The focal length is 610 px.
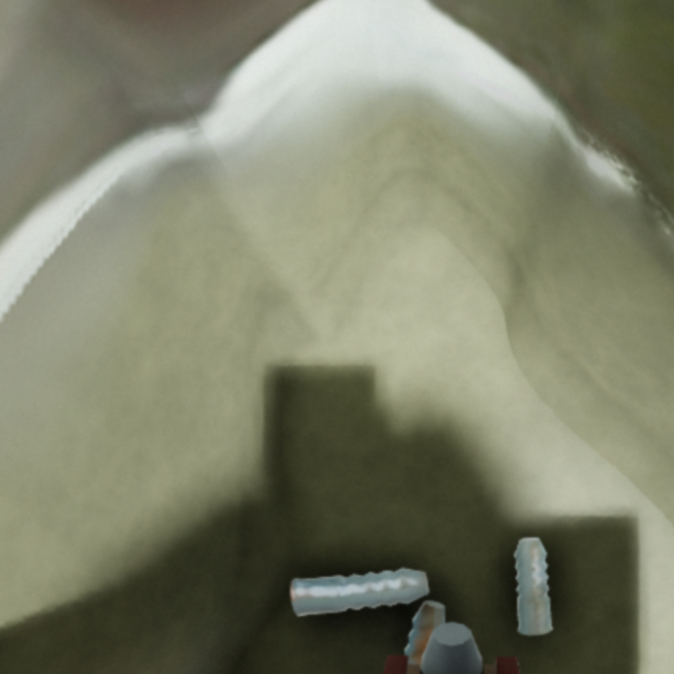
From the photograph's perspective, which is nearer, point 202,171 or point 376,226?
point 202,171

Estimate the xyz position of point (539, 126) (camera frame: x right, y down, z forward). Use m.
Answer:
(0.039, -0.041, 0.109)

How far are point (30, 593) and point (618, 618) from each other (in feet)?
0.440

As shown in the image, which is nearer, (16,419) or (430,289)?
(16,419)

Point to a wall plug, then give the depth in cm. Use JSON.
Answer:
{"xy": [539, 613], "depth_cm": 13.0}

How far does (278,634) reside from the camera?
150 millimetres

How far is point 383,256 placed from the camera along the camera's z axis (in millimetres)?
158

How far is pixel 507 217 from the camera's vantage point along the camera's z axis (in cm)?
13.7

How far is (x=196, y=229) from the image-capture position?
0.418ft

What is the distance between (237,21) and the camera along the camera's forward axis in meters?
0.096

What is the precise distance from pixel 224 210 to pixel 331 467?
6.9 centimetres

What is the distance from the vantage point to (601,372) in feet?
0.428

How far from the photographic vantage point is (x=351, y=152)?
0.447 feet

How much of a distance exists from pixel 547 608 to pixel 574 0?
0.132 m

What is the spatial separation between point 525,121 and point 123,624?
0.439 ft

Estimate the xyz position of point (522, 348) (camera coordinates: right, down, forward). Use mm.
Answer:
(46, 3, 145)

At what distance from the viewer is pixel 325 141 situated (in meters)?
0.128

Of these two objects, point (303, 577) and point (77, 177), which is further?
point (303, 577)
